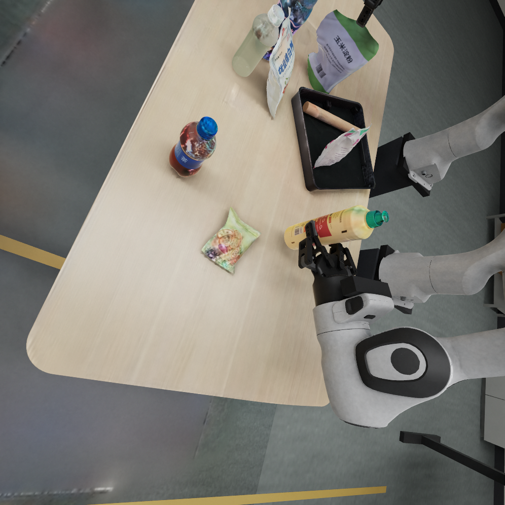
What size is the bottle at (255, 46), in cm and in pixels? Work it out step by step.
Physical size ≈ 13.1 cm
Edge pixels: (240, 75), (270, 21)
Size in the image = sqrt((270 - 240)^2 + (75 - 21)^2) = 62 px
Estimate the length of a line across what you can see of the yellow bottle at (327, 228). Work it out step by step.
Physical size ≈ 5.7 cm
Edge pixels: (325, 215), (330, 244)
Size in the image = sqrt((330 - 325)^2 + (244 - 215)^2) = 29 px
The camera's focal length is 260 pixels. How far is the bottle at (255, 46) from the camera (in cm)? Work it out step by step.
Distance from the camera = focal length * physical size / size in the image = 260 * 13.1 / 62 = 54.9 cm
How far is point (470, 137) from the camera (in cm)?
81.5
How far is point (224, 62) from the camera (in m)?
0.611
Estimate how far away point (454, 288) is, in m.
0.673
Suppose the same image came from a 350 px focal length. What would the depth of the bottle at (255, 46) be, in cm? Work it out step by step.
Distance from the camera = focal length * physical size / size in the image = 350 * 13.1 / 62 = 74.0 cm
